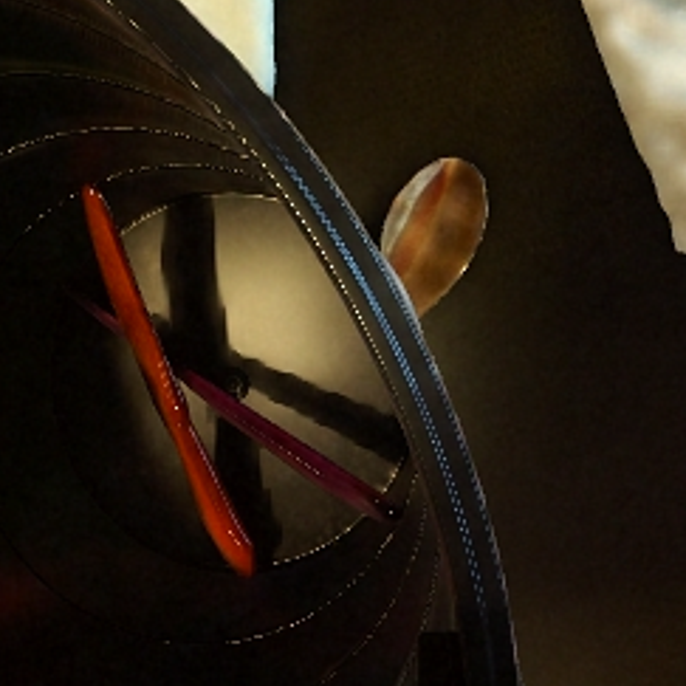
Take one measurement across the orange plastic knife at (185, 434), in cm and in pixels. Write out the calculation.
Real size ≈ 17.3 cm
Endpoints: (81, 192), (247, 578)
Size in the image = √((247 − 81)² + (578 − 192)²) = 420 px
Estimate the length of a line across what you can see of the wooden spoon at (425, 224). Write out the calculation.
Real size ≈ 4.8 cm
Endpoints: (395, 199), (471, 262)
Size in the image = √((471 − 395)² + (262 − 199)²) = 99 px
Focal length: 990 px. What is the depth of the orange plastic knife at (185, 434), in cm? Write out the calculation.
Distance = focal length × real size / size in the image = 990 × 17.3 / 420 = 40.8 cm
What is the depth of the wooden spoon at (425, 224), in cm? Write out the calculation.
Distance = focal length × real size / size in the image = 990 × 4.8 / 99 = 48.0 cm
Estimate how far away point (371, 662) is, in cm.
29.9
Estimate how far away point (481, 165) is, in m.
0.485
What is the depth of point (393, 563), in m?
0.338
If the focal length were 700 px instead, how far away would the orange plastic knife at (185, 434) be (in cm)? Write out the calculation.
Distance = focal length × real size / size in the image = 700 × 17.3 / 420 = 28.8 cm
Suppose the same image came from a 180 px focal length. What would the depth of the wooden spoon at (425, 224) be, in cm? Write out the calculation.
Distance = focal length × real size / size in the image = 180 × 4.8 / 99 = 8.7 cm
